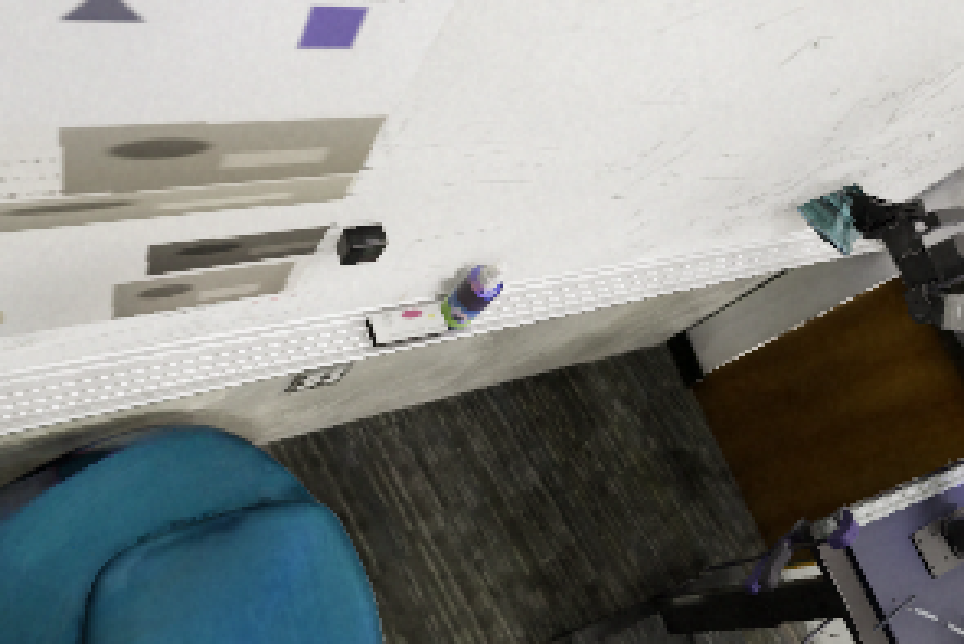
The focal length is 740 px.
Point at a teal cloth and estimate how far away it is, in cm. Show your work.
Position in the image: (828, 217)
Opposite edges: (827, 193), (852, 251)
Size in the image = sqrt((852 - 827)**2 + (251 - 193)**2) = 63 px
Actual size ~ 11.9 cm
Depth = focal length * actual size / size in the image = 740 * 11.9 / 63 = 139.8 cm
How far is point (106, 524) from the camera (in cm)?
122.4
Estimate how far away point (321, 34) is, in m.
0.554
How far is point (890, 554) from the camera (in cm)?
119.5
